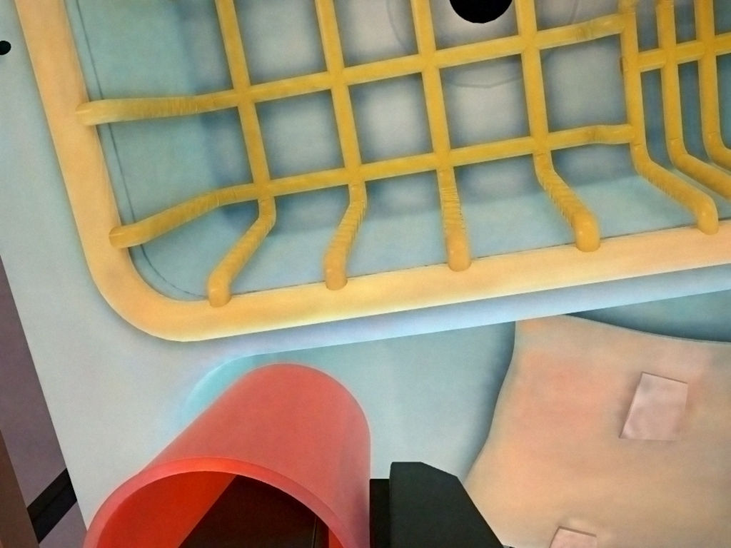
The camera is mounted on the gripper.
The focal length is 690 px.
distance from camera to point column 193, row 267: 7 inches
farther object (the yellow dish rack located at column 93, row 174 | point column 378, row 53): Point column 378, row 53
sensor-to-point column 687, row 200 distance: 5 inches
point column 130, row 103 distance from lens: 6 inches
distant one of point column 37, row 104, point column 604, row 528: Point column 604, row 528
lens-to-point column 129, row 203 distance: 6 inches
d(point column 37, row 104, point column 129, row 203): 1 inch
